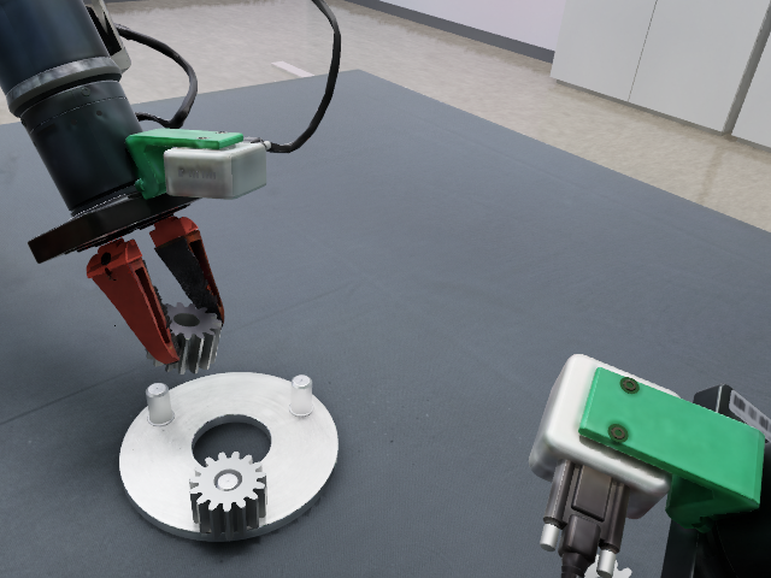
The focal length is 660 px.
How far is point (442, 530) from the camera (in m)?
0.391
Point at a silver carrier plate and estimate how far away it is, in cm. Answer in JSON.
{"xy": [290, 487], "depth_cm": 40.0}
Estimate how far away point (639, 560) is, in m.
0.383
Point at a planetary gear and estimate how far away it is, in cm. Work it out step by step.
Location: (221, 509)
Endpoints: (228, 459), (228, 540)
Size in pixels = 540 - 459 = 81 px
Actual size ≈ 4.4 cm
Distance from the camera = focal length · actual size / size in pixels = 660 · 4.4 / 81 = 35.9 cm
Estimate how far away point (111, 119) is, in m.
0.356
